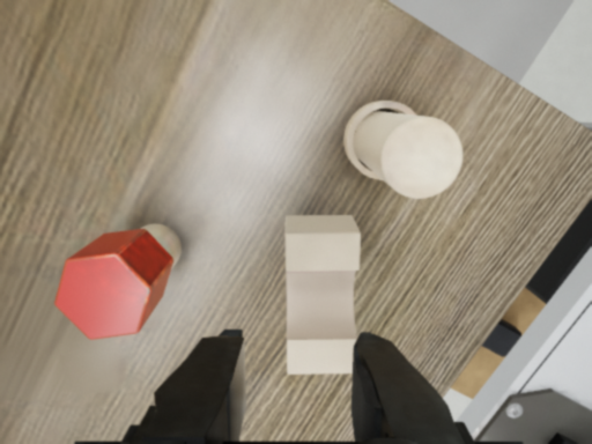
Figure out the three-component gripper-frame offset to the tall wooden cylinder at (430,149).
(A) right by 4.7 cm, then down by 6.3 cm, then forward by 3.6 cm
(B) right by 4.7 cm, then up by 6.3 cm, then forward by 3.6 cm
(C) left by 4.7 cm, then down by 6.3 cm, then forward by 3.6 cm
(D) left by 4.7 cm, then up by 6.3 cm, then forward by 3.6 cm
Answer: B
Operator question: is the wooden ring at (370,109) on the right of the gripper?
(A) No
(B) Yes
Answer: B
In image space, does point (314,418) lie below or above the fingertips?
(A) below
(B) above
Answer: A
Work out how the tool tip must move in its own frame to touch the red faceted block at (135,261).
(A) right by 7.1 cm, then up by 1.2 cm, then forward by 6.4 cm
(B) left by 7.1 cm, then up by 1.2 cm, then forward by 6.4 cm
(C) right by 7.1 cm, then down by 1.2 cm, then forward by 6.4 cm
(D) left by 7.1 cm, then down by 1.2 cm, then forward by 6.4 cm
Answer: B
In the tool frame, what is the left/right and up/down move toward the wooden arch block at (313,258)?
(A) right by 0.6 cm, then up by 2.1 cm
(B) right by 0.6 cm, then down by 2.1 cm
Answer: A
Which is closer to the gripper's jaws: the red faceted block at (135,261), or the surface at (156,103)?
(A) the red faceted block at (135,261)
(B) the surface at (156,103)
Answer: A
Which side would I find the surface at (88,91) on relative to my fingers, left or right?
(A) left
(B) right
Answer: A
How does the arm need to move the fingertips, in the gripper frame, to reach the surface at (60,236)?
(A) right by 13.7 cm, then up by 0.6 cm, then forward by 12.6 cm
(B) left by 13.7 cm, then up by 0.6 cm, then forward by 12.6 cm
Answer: B
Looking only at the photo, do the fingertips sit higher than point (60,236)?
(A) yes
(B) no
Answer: B
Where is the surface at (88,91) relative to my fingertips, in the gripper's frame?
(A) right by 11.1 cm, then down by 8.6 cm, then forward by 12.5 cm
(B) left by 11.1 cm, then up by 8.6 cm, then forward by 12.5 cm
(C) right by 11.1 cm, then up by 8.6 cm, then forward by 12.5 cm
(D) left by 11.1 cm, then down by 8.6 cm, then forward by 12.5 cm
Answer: B
